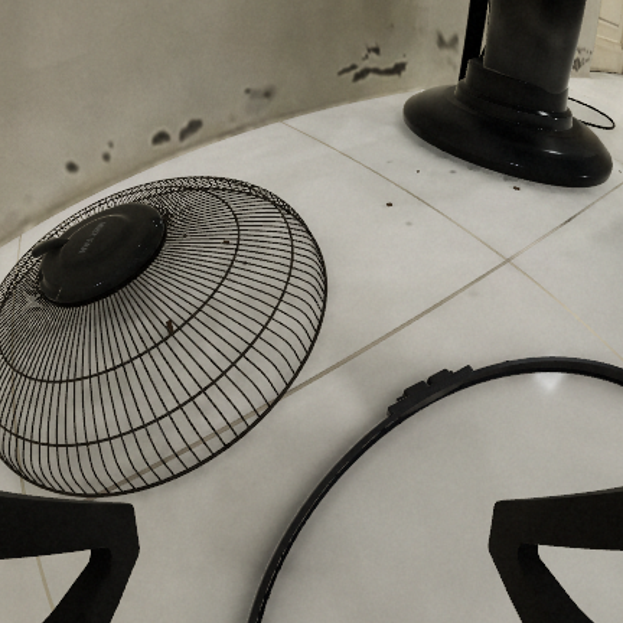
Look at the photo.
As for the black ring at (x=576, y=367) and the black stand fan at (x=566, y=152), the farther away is the black stand fan.
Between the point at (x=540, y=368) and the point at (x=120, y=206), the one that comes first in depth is the point at (x=540, y=368).
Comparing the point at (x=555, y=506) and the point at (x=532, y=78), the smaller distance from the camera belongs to the point at (x=555, y=506).
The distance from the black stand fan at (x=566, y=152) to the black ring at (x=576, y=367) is 28.8 cm.
